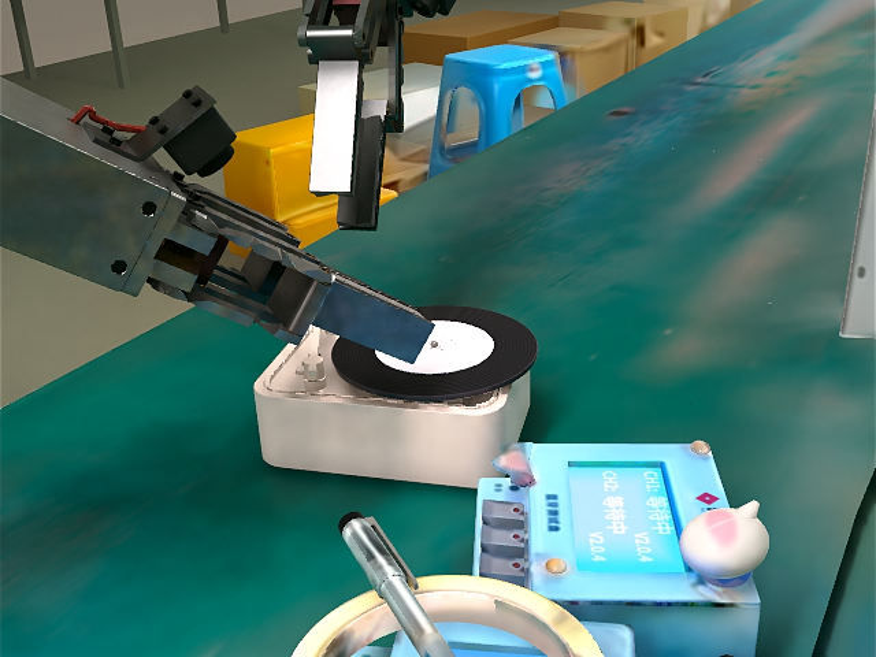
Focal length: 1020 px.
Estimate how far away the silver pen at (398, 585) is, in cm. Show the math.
True size ~ 1.3 cm
Endpoints: (381, 597), (414, 576)
Size in the image = sqrt((414 - 381)**2 + (597 - 576)**2) = 39 px
Distance from the camera = focal length * true size / size in the image = 1020 * 1.3 / 39 = 34.0 cm
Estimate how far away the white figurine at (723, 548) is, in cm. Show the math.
True size ~ 2.9 cm
Endpoints: (683, 558), (769, 538)
Size in the image = sqrt((769 - 683)**2 + (558 - 538)**2) = 88 px
Distance from the camera = focal length * true size / size in the image = 1020 * 2.9 / 88 = 33.6 cm
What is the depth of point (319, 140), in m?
0.49
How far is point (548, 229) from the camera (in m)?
0.82
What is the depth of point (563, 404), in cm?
55.7
